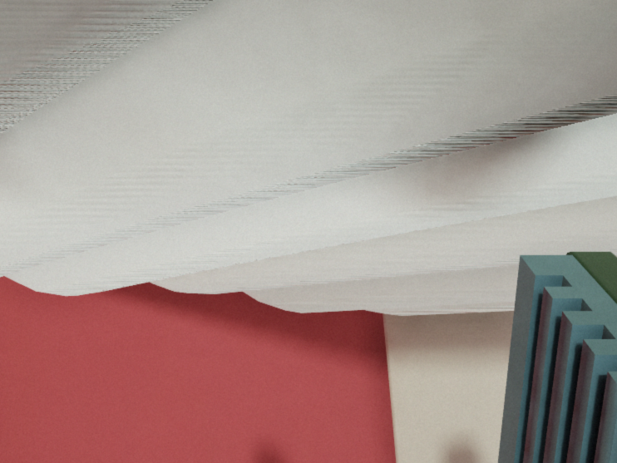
does the camera sit more than 7 in from point (56, 458)
Format: JSON
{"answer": true}
So how far away from us is point (458, 366) in this picture in inches? Format: JSON
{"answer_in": 9.5}
Which one is closer to the lens, point (613, 186) or point (553, 445), in this image? Format: JSON
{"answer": "point (553, 445)"}
Find the depth of point (411, 284). Report lengths in inches. Format: JSON
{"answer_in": 7.1}
